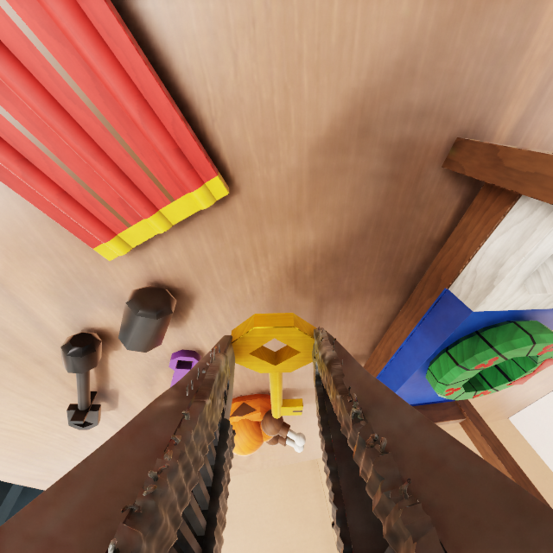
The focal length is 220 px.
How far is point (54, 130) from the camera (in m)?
0.068
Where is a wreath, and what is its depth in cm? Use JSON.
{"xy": [460, 374], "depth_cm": 11.5}
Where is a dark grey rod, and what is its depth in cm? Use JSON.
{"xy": [85, 345], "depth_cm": 12.8}
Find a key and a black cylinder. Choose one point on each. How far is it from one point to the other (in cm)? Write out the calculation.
Key: at (297, 335), depth ≈ 8.6 cm
Black cylinder: at (144, 315), depth ≈ 10.7 cm
Offset in the image plane ≈ 7.2 cm
Depth offset = 10.7 − 8.6 = 2.1 cm
Straight-line distance = √(offset in the image plane² + depth offset²) = √(7.2² + 2.1²) = 7.5 cm
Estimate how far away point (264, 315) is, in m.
0.086
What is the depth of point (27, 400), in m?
0.173
